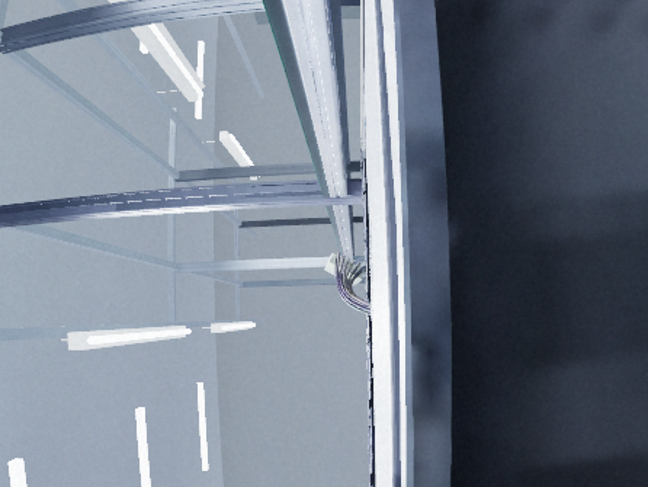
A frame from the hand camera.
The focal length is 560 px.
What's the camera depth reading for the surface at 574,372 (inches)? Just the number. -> 3.9
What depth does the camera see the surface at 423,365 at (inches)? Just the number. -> 2.4
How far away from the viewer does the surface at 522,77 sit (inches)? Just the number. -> 4.2
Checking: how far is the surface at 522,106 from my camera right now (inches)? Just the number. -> 4.2
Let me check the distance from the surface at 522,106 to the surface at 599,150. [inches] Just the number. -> 0.7
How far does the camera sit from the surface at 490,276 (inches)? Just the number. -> 4.0
